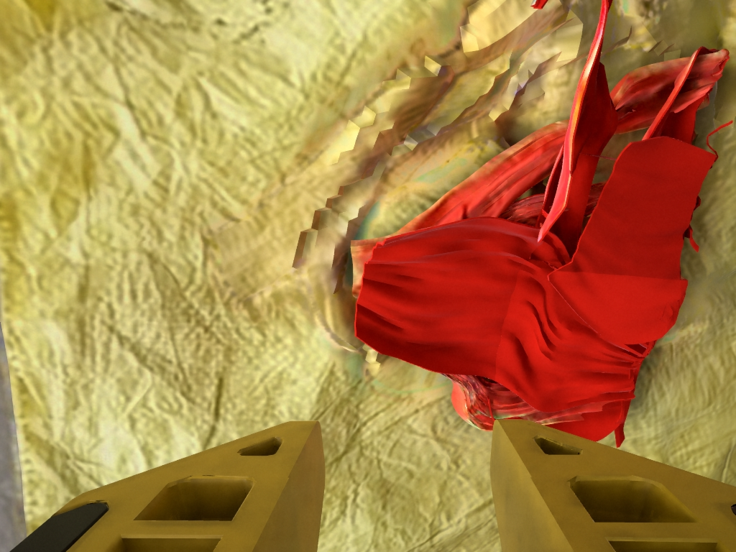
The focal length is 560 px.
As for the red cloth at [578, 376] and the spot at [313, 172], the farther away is the red cloth at [578, 376].
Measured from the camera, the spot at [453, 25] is 18.2 cm away.
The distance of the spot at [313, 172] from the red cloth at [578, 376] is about 13.6 cm.
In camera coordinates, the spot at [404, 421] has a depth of 23.4 cm.
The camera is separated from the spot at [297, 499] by 7.7 cm.
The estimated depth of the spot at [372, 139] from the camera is 18.0 cm.
